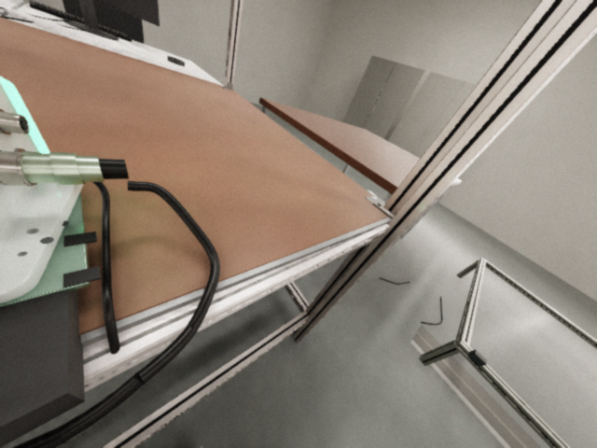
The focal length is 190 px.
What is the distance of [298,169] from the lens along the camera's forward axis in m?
0.502

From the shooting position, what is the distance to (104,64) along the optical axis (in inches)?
23.71

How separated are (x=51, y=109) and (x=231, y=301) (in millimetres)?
466

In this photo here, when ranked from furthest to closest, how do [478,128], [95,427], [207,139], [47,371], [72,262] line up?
[95,427] > [207,139] > [478,128] > [72,262] > [47,371]

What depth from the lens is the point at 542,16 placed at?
27.2cm

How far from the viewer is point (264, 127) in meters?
0.703

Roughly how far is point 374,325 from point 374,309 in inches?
4.37

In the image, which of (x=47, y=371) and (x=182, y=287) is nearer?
(x=47, y=371)

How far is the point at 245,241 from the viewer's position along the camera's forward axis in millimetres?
247

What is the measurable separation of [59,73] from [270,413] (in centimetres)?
117.2

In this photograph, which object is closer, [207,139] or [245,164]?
[245,164]

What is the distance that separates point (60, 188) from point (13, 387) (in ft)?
0.532

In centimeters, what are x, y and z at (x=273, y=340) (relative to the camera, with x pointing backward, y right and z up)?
(-70.0, -9.4, -44.0)

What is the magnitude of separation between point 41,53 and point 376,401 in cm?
164.2

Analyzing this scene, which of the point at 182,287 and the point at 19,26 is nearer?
the point at 182,287

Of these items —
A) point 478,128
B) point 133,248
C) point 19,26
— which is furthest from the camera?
point 19,26

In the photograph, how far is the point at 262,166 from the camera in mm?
438

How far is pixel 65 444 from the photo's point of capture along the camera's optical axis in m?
0.500

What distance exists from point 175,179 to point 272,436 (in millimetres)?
882

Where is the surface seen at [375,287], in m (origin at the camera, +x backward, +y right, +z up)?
(-1.354, 0.563, -0.468)

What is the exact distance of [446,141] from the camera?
37.7 cm

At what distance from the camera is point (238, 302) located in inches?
7.72

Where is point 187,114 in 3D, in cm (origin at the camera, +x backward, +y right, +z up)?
(-52.6, -31.5, 31.2)
